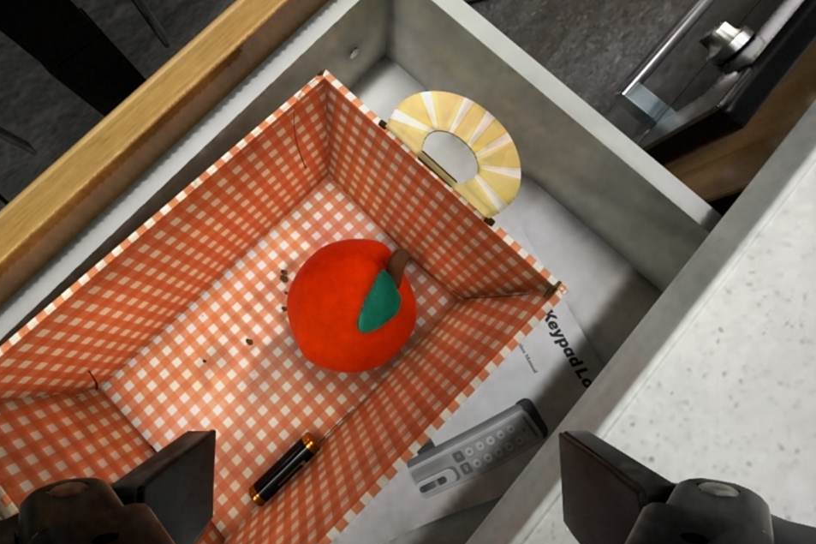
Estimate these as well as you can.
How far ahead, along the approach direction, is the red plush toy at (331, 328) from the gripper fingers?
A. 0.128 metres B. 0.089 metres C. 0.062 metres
A

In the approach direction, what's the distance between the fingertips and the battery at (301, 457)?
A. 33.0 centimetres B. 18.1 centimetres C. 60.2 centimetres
B

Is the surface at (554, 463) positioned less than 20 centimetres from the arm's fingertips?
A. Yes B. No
A

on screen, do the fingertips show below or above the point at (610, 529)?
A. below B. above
B

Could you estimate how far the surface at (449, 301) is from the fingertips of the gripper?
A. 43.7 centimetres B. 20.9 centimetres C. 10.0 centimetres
B

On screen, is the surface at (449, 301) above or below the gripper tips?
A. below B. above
B

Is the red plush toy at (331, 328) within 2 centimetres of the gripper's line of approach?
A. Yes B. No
B

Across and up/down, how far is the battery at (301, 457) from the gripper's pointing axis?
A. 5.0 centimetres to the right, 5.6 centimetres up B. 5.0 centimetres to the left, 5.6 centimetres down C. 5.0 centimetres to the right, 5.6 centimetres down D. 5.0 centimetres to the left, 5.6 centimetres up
B

